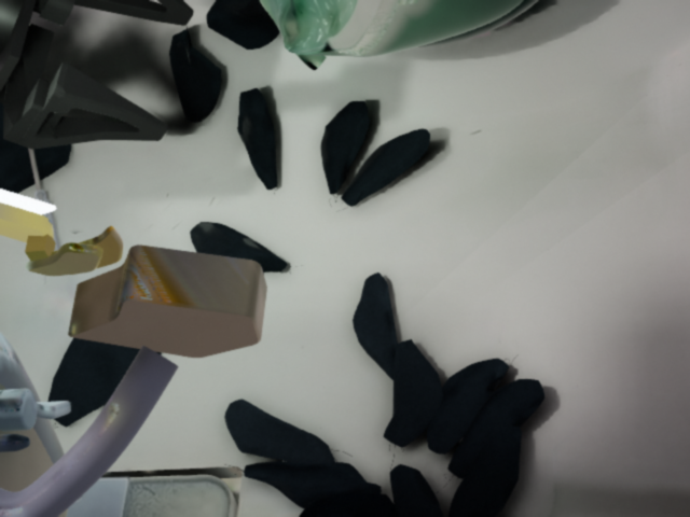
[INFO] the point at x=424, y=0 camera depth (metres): 1.123
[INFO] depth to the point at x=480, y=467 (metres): 1.044
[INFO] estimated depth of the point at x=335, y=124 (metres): 1.199
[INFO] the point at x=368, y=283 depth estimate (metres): 1.131
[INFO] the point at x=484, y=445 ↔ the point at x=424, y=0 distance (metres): 0.248
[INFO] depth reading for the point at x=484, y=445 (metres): 1.053
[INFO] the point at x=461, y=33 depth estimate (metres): 1.194
